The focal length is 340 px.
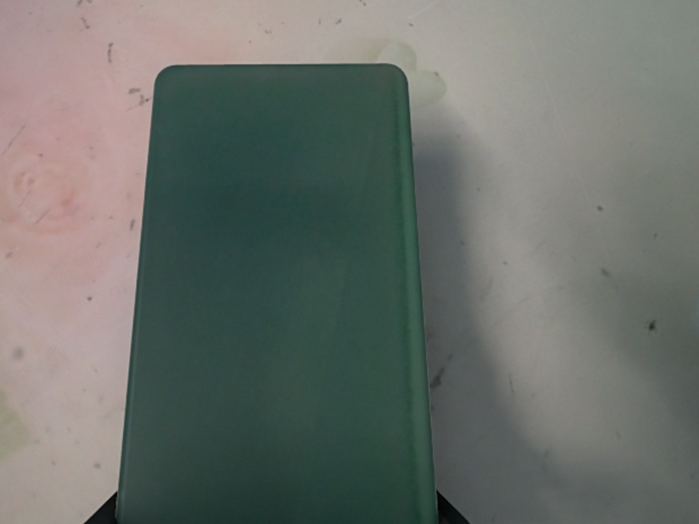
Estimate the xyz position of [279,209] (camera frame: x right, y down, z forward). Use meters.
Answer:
(-0.019, -0.013, 0.087)

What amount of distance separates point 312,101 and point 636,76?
0.502 ft

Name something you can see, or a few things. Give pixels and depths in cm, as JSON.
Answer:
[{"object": "dark green case", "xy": [318, 175], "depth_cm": 9.1}]

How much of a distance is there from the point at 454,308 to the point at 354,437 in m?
0.077

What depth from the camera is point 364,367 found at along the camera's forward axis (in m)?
0.080

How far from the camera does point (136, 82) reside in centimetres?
14.1

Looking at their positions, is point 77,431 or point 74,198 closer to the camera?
point 77,431

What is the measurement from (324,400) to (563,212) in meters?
0.128

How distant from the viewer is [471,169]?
0.155 meters

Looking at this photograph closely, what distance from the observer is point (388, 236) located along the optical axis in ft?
0.294

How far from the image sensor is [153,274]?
3.01 inches

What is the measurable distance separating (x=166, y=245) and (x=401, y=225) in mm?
59

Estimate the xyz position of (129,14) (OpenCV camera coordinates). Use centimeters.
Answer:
(-10.1, -11.1, 14.9)

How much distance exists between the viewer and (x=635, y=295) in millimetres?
152

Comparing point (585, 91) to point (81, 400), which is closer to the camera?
point (81, 400)

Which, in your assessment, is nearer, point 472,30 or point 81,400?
point 81,400

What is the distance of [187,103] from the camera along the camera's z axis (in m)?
0.091

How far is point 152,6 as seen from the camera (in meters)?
0.151
